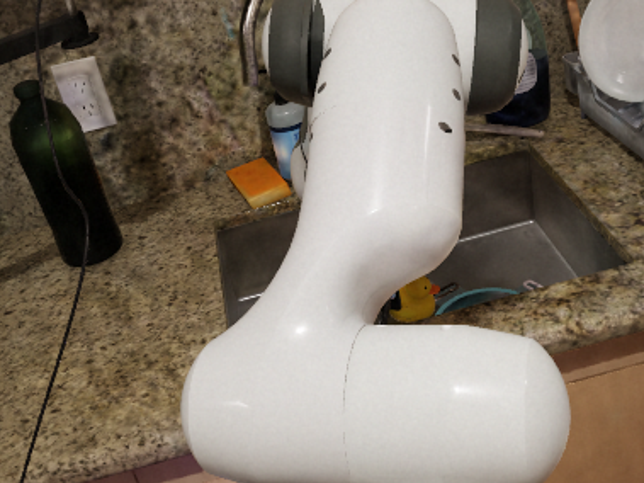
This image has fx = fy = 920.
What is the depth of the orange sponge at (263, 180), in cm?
154.0
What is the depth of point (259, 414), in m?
0.562
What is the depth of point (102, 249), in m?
1.387
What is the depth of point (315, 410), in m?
0.551
